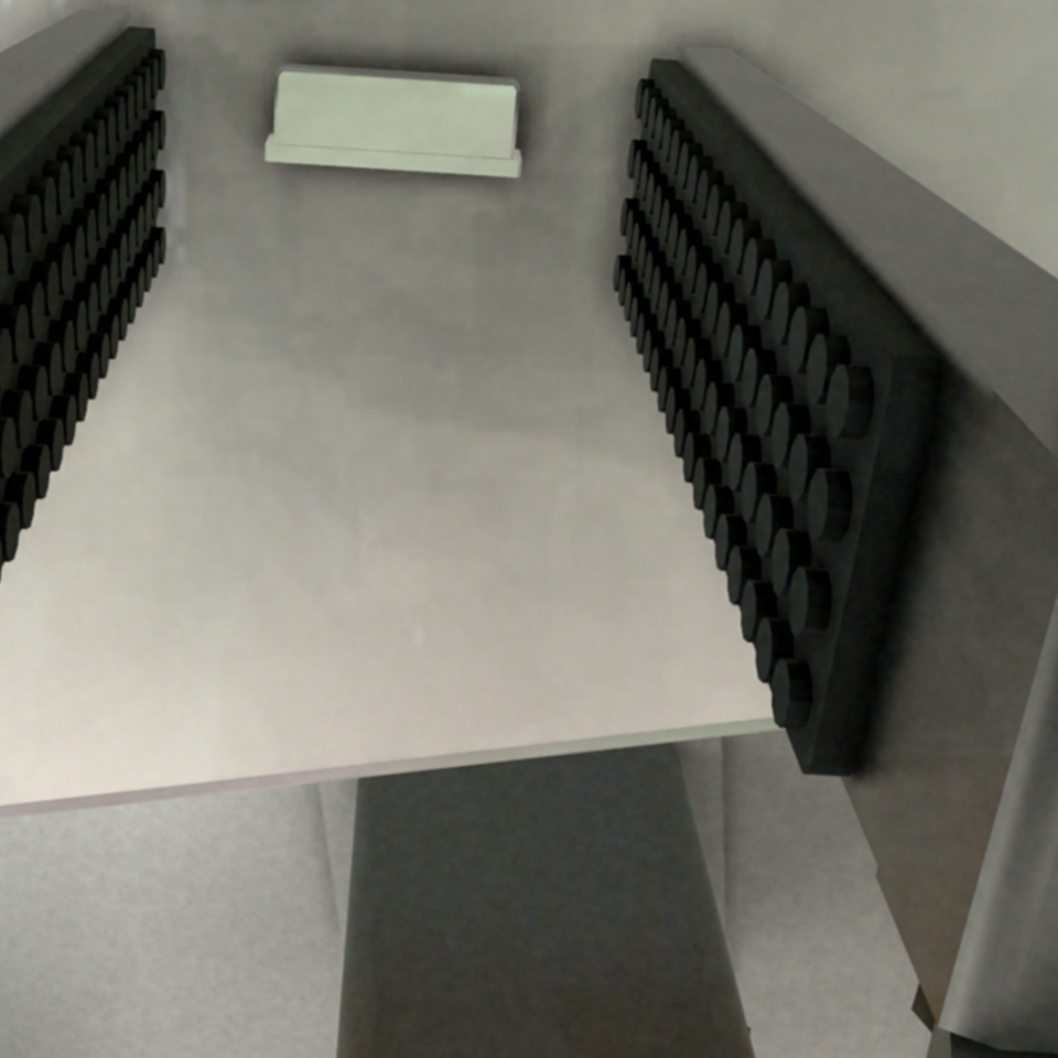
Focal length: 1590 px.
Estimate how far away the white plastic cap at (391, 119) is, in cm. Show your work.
Real size ≈ 2.1 cm
Edge pixels: (274, 112), (516, 127)
Size in pixels = √((516 - 274)² + (127 - 112)²) = 242 px
Depth = focal length · real size / size in pixels = 1590 · 2.1 / 242 = 13.8 cm
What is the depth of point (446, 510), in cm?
16.0
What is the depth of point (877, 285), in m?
0.072
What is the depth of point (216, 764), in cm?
17.4
